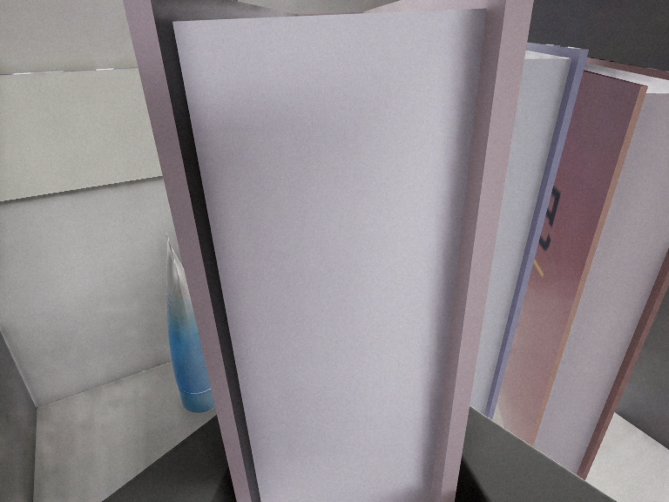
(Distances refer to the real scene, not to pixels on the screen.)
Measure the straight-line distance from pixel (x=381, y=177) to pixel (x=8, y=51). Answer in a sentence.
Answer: Measured in 3D, the distance from pixel (x=381, y=177) to pixel (x=8, y=51) is 28.8 cm.
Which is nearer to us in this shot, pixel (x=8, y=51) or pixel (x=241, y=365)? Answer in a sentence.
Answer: Between pixel (x=8, y=51) and pixel (x=241, y=365), the one more in the foreground is pixel (x=241, y=365).
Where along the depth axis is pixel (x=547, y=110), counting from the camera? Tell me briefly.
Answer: Looking through the camera, pixel (x=547, y=110) is about 12.5 cm away.
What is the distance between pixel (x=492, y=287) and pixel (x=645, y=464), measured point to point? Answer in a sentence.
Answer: Measured point to point, pixel (x=492, y=287) and pixel (x=645, y=464) are 22.9 cm apart.
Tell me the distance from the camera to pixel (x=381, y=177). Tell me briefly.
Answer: Along the camera's viewing axis, pixel (x=381, y=177) is 4.2 cm out.
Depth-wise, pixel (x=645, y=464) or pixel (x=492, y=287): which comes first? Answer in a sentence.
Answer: Between pixel (x=645, y=464) and pixel (x=492, y=287), the one more in the foreground is pixel (x=492, y=287).
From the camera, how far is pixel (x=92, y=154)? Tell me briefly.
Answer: The camera sees pixel (x=92, y=154) at a depth of 27.3 cm.
